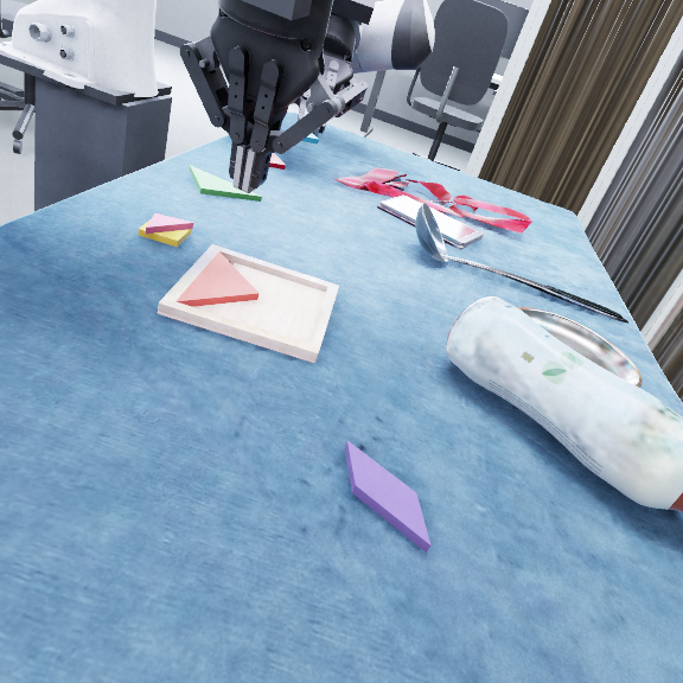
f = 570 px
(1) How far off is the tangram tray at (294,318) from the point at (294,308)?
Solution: roughly 1.5 centimeters
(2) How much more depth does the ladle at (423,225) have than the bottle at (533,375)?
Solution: roughly 22.1 centimeters
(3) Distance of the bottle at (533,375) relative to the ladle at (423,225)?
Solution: roughly 27.0 centimeters
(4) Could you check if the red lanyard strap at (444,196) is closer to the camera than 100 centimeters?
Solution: yes
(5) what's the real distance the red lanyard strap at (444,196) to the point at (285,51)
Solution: roughly 51.3 centimeters
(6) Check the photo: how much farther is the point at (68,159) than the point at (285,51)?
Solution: roughly 48.0 centimeters
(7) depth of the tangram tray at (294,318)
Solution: roughly 44.3 centimeters
